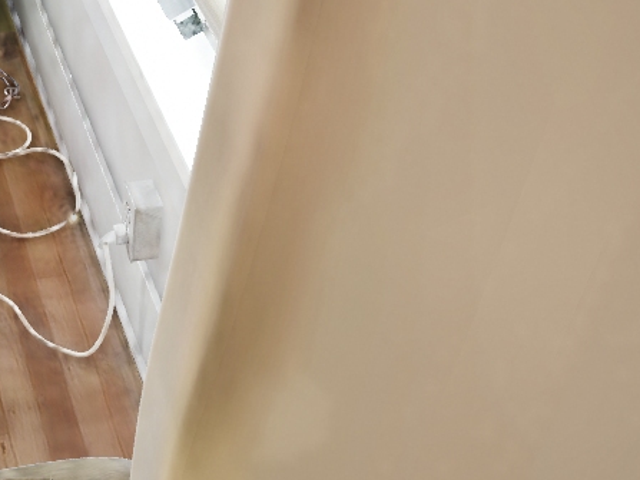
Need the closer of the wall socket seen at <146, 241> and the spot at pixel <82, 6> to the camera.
the wall socket seen at <146, 241>
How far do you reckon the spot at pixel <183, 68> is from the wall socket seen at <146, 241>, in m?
0.61 m
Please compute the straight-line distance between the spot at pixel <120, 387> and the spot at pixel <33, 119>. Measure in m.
0.74 m
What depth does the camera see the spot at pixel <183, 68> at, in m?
1.23 m
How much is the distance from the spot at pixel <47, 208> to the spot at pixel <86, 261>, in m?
0.16 m
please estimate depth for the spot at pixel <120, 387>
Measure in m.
1.93 m
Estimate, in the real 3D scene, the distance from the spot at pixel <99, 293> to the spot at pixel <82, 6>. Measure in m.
0.50 m
